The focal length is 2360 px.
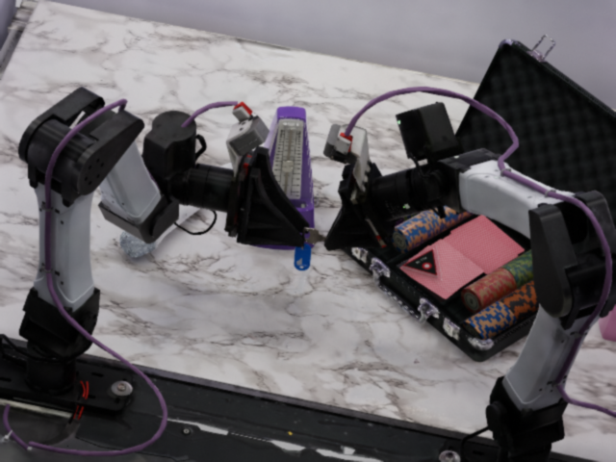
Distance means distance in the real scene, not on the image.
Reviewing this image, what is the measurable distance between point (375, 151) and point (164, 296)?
1.434 ft

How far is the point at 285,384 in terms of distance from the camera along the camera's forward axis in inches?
120.71

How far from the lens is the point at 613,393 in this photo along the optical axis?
3.106 metres

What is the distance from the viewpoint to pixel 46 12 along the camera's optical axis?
3.583 m

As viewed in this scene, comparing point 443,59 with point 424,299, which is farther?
point 443,59

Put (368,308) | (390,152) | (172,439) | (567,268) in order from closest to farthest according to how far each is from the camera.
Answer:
1. (567,268)
2. (172,439)
3. (368,308)
4. (390,152)

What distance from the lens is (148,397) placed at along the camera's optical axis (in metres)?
3.025

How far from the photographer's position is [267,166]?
9.997ft

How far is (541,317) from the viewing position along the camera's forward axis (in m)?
2.757

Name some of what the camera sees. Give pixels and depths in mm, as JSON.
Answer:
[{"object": "playing card", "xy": [475, 249], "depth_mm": 3243}]

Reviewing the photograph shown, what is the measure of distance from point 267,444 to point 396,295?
32.5 centimetres

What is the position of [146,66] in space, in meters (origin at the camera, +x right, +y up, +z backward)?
(-0.240, 0.245, -3.511)

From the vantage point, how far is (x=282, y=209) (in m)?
3.067

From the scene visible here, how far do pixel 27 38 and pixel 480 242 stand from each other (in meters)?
0.779

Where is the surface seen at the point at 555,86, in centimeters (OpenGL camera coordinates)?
(34.0, 19.9, -322.8)

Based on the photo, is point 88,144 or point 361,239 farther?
point 361,239

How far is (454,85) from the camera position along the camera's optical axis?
354.3 cm

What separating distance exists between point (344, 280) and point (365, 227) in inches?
9.62
